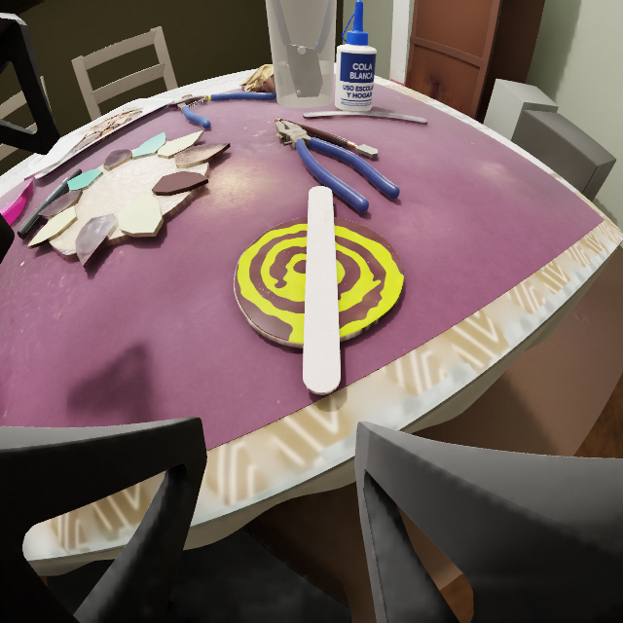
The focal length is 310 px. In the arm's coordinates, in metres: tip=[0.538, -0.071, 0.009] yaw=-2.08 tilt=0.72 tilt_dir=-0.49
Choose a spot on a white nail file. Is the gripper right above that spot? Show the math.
White nail file: pixel (315, 348)
Going straight down, the gripper lands at: (296, 467)
Offset right in the image ≈ 0.010 m
Offset up in the image ≈ 0.062 m
Image right, in the arm's axes = (cos(yaw), sin(yaw)) = (cos(-2.08), sin(-2.08)) = (-0.487, -0.873)
Image up, in the arm's axes = (-sin(yaw), cos(yaw)) = (0.873, -0.487)
Move = offset right × image right + offset up × image up = 0.010 × (-0.487, -0.873) + 0.062 × (0.873, -0.487) = (0.049, -0.039) m
New position = tip + move = (0.538, -0.071) + (0.049, -0.039) = (0.587, -0.110) m
Length of the move = √(0.049² + (-0.039)²) = 0.063 m
Lined up (within 0.02 m)? 0.063 ≥ 0.02, so no
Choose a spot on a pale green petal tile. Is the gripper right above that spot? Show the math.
Pale green petal tile: pixel (45, 233)
Going straight down, the gripper lands at: (296, 467)
Offset right in the image ≈ -0.281 m
Offset up in the image ≈ 0.190 m
Image right, in the arm's axes = (cos(yaw), sin(yaw)) = (cos(-2.08), sin(-2.08)) = (-0.487, -0.873)
Image up, in the arm's axes = (-sin(yaw), cos(yaw)) = (0.873, -0.487)
Move = offset right × image right + offset up × image up = -0.281 × (-0.487, -0.873) + 0.190 × (0.873, -0.487) = (0.303, 0.153) m
New position = tip + move = (0.538, -0.071) + (0.303, 0.153) = (0.841, 0.082) m
Length of the move = √(0.303² + 0.153²) = 0.339 m
Lined up (within 0.02 m)? 0.339 ≥ 0.02, so no
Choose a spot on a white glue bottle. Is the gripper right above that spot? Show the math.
White glue bottle: pixel (349, 67)
Going straight down, the gripper lands at: (296, 467)
Offset right in the image ≈ 0.061 m
Offset up in the image ≈ 0.444 m
Image right, in the arm's axes = (cos(yaw), sin(yaw)) = (cos(-2.08), sin(-2.08)) = (-0.487, -0.873)
Image up, in the arm's axes = (-sin(yaw), cos(yaw)) = (0.873, -0.487)
Move = offset right × image right + offset up × image up = 0.061 × (-0.487, -0.873) + 0.444 × (0.873, -0.487) = (0.358, -0.269) m
New position = tip + move = (0.538, -0.071) + (0.358, -0.269) = (0.896, -0.340) m
Length of the move = √(0.358² + (-0.269)²) = 0.448 m
Lined up (within 0.02 m)? 0.448 ≥ 0.02, so no
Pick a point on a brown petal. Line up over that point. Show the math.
Brown petal: pixel (192, 181)
Going straight down, the gripper lands at: (296, 467)
Offset right in the image ≈ -0.106 m
Offset up in the image ≈ 0.234 m
Image right, in the arm's axes = (cos(yaw), sin(yaw)) = (cos(-2.08), sin(-2.08)) = (-0.487, -0.873)
Image up, in the arm's axes = (-sin(yaw), cos(yaw)) = (0.873, -0.487)
Move = offset right × image right + offset up × image up = -0.106 × (-0.487, -0.873) + 0.234 × (0.873, -0.487) = (0.256, -0.021) m
New position = tip + move = (0.538, -0.071) + (0.256, -0.021) = (0.794, -0.092) m
Length of the move = √(0.256² + (-0.021)²) = 0.257 m
Lined up already (within 0.02 m)? 0.257 ≥ 0.02, so no
